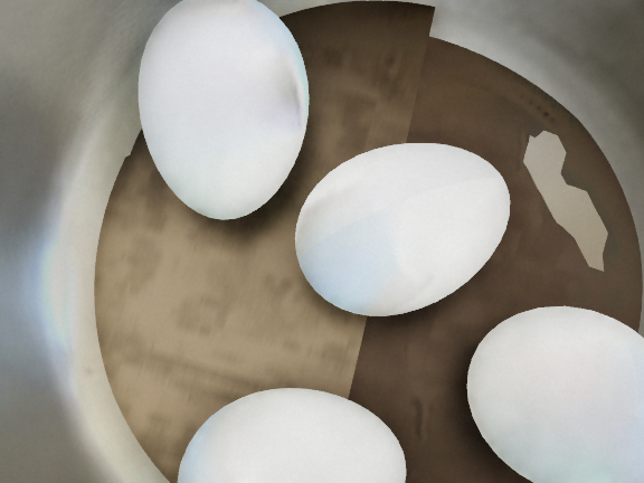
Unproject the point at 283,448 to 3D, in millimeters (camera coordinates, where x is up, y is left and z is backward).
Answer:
(-49, 9, -117)

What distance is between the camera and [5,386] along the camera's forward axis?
4.78 inches

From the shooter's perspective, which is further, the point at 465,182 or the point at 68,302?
the point at 68,302

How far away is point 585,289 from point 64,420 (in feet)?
0.53

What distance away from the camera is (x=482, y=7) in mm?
156

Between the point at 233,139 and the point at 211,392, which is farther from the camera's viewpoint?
the point at 211,392

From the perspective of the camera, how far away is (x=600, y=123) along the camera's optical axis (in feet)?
0.52

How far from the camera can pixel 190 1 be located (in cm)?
12.3

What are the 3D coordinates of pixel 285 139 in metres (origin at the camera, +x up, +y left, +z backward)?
(0.026, 0.009, -0.127)

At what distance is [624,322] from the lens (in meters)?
0.16

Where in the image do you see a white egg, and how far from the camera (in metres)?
[424, 220], 0.114 metres

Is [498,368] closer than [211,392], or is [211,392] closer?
[498,368]

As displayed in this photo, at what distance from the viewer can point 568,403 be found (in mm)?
100

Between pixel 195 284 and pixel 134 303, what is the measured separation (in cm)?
1.9

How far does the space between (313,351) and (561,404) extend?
0.249 feet

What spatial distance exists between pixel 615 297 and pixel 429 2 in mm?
113

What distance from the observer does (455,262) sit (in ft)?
0.39

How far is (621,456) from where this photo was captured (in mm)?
97
